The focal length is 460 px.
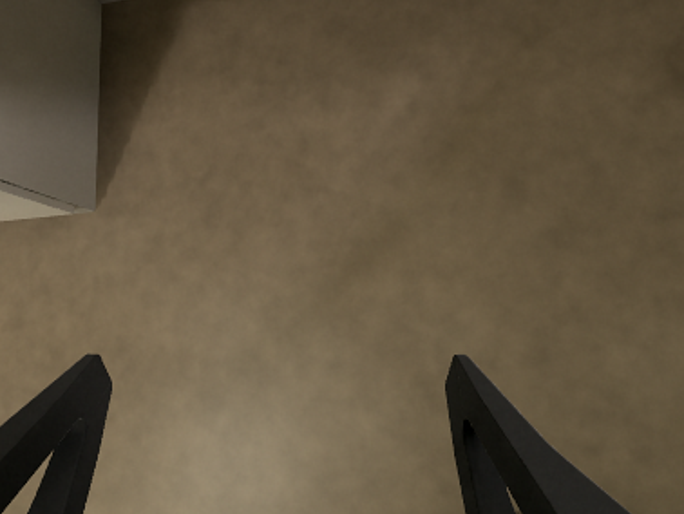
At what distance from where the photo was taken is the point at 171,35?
101.2 cm

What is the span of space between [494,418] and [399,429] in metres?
0.80

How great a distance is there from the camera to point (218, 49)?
0.99 meters

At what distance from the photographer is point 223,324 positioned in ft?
2.98

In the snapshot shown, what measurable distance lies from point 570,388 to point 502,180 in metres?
0.38

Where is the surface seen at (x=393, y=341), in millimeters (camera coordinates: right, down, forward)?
(88, 155, 863)

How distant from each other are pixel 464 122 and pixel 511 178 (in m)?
0.14

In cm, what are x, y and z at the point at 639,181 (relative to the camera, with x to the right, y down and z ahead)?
(51.2, -13.1, 84.5)

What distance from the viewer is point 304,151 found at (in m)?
0.93

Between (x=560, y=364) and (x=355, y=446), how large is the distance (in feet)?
1.26

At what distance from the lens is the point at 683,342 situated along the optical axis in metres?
0.80

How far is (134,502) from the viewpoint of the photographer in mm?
886

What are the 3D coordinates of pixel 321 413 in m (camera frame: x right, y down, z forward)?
(-0.046, 0.290, 0.863)

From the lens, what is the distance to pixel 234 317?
0.91 meters

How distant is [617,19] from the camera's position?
0.89 m

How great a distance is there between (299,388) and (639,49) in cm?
87.9

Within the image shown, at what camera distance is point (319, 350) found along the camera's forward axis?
87.8 centimetres
